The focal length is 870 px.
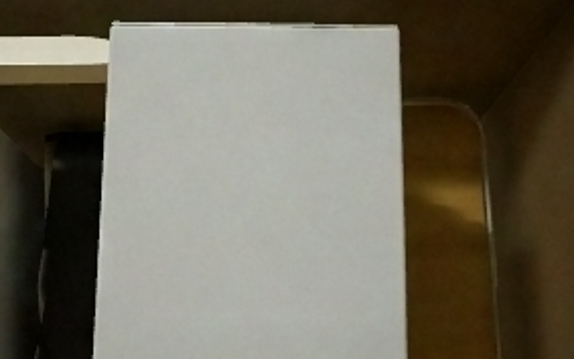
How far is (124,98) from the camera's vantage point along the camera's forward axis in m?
0.157

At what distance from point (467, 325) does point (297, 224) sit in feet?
0.351

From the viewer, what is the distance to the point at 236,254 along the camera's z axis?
0.494ft

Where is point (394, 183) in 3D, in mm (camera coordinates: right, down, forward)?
(19, 1, 154)

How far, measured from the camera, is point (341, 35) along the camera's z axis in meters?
0.161

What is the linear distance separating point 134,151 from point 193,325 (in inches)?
1.30

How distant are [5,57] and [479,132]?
275 millimetres

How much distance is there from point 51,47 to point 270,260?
323 mm

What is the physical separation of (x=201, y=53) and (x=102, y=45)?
0.296 m

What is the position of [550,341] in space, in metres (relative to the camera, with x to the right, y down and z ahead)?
(0.068, 0.042, 0.223)

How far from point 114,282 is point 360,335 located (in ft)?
0.142

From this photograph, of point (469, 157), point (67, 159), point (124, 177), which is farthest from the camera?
point (67, 159)

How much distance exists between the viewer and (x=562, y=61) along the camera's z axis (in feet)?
0.689

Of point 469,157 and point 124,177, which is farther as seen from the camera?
point 469,157

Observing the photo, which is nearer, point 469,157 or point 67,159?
point 469,157

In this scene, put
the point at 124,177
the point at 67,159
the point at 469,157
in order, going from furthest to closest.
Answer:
the point at 67,159, the point at 469,157, the point at 124,177

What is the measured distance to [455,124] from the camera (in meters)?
0.256

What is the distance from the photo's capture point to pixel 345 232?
5.98 inches

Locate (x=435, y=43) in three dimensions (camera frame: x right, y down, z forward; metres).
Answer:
(0.038, -0.035, 0.224)

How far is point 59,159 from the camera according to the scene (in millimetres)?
277

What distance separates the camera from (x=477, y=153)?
25.4 centimetres

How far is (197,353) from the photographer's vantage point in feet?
0.481
